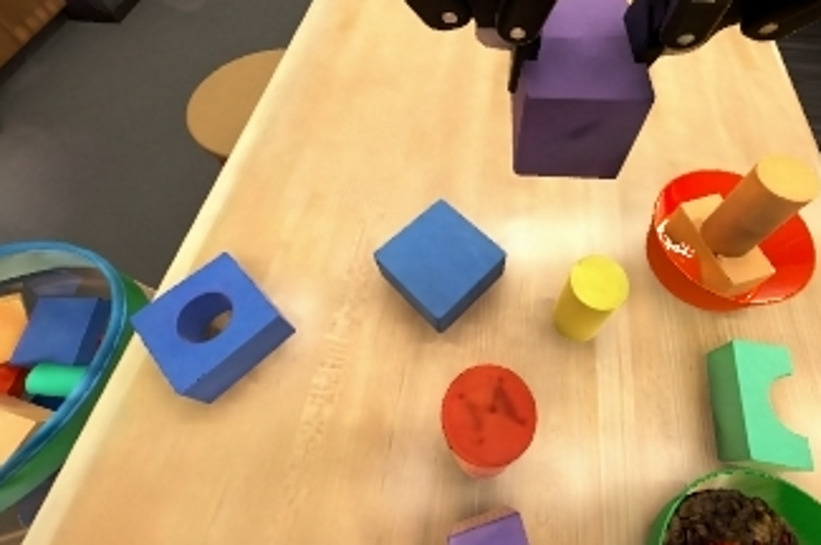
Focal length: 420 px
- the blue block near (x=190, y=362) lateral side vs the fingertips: left
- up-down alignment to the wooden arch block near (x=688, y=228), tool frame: 3.7cm down
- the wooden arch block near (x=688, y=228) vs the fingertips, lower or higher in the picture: lower
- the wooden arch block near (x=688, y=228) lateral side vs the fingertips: right
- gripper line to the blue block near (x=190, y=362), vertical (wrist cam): 13.3cm down
